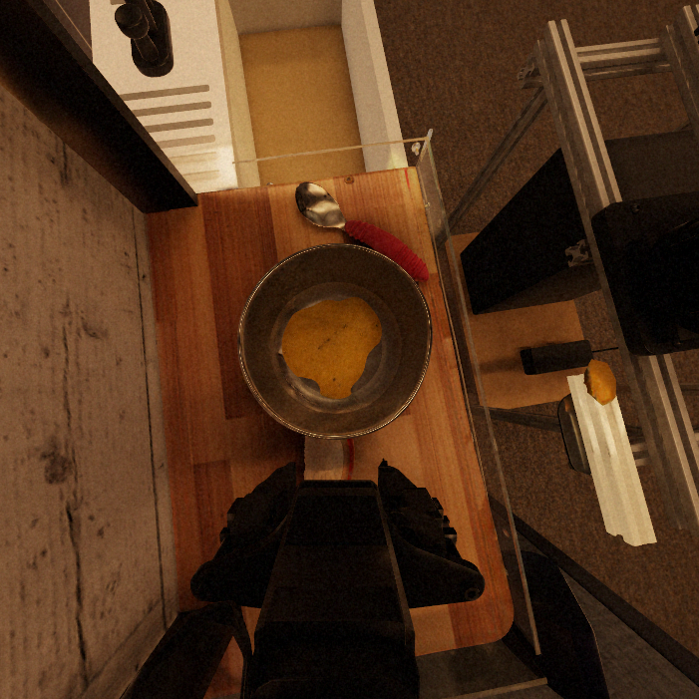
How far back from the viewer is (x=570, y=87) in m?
0.256

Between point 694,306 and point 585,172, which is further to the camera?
point 585,172

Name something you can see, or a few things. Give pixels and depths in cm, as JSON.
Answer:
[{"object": "yellow cloth", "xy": [340, 358], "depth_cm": 18.8}, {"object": "spoon", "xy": [329, 214], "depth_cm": 21.7}, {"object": "silver metal container", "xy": [412, 343], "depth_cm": 16.5}]

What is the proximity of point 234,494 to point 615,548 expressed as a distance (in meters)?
1.096

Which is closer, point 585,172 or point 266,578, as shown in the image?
point 266,578

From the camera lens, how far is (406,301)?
0.538 feet

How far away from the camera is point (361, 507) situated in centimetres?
6.6

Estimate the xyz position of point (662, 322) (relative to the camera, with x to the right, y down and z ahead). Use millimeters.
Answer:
(243, -19, 200)

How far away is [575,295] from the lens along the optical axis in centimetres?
56.7

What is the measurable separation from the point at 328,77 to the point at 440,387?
455 millimetres

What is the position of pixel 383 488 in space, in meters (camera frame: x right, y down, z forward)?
(0.017, 0.074, 0.123)

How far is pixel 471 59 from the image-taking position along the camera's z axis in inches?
37.02

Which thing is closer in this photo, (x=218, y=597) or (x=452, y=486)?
(x=218, y=597)

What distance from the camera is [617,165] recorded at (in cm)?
35.4

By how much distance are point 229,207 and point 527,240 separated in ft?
1.481

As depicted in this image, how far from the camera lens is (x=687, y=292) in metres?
0.182

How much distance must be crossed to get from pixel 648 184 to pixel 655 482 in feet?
2.893

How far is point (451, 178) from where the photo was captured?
85.5 centimetres
